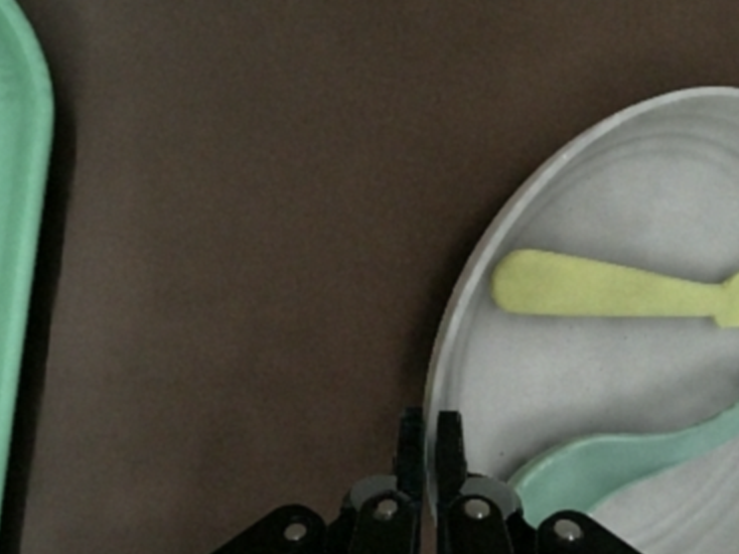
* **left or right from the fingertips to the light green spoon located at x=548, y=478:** right
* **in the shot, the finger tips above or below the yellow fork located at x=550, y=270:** below
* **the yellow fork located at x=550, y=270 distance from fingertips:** 6 centimeters
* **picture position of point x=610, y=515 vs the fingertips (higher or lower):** lower
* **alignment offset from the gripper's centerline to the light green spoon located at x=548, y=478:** right by 4 centimeters, down by 3 centimeters
